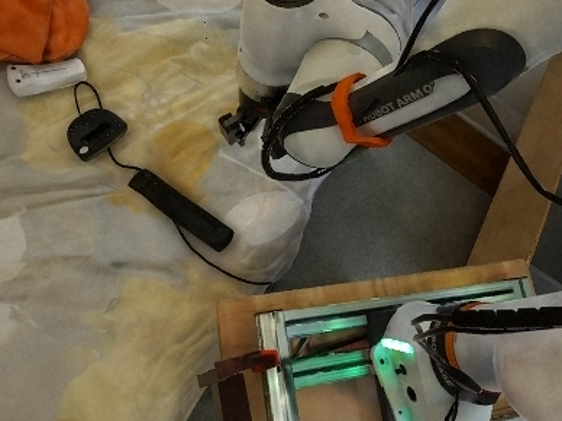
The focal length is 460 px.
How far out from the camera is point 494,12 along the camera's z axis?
0.321 m

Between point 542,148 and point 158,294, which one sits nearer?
point 158,294

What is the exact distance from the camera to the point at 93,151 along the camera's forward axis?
80.7cm

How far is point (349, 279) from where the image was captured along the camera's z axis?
5.395ft

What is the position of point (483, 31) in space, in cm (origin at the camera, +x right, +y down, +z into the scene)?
(13.9, -12.4, 32.6)

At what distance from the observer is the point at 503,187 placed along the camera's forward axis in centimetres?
126.8

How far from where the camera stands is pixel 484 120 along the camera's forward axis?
6.429 ft

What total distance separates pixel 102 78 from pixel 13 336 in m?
0.482

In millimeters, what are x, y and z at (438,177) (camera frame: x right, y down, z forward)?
(627, -133, 1877)

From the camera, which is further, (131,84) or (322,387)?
(131,84)

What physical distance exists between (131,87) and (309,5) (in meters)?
0.537

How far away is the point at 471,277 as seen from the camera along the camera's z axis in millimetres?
871

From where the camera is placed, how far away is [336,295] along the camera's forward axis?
78.9 cm

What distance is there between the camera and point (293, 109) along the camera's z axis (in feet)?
1.470

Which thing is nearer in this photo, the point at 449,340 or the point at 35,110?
the point at 449,340

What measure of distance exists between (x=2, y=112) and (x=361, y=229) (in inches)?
48.09

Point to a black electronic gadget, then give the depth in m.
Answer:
[96, 125], 0.820 m

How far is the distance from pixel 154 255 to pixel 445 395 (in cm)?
50.6

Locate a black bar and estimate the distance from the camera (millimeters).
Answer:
(193, 214), 838 millimeters
